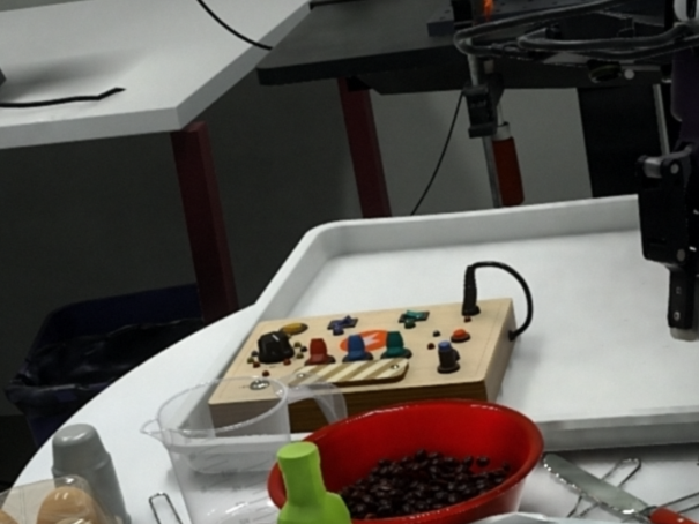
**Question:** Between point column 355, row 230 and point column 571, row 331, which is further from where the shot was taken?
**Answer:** point column 355, row 230

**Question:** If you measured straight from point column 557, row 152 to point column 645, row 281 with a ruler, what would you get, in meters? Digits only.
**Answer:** 1.62

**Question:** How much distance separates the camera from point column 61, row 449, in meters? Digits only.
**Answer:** 1.26

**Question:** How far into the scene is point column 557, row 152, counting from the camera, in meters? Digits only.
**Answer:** 3.13

